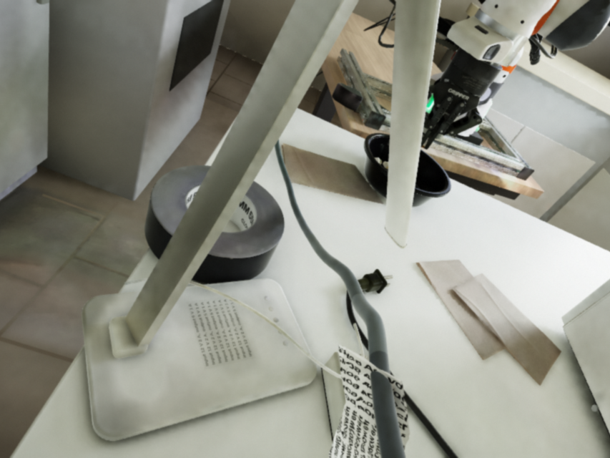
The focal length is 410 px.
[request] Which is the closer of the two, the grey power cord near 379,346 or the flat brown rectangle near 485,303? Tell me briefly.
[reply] That would be the grey power cord.
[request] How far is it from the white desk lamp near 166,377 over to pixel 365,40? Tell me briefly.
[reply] The distance is about 58.7 inches.
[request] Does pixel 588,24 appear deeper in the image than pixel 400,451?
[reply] Yes.
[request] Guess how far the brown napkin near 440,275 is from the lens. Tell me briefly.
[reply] It's about 24.2 inches away.
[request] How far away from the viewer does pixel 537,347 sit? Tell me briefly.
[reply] Maybe 22.9 inches.
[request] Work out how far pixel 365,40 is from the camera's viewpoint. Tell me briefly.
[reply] I'd estimate 60.2 inches.
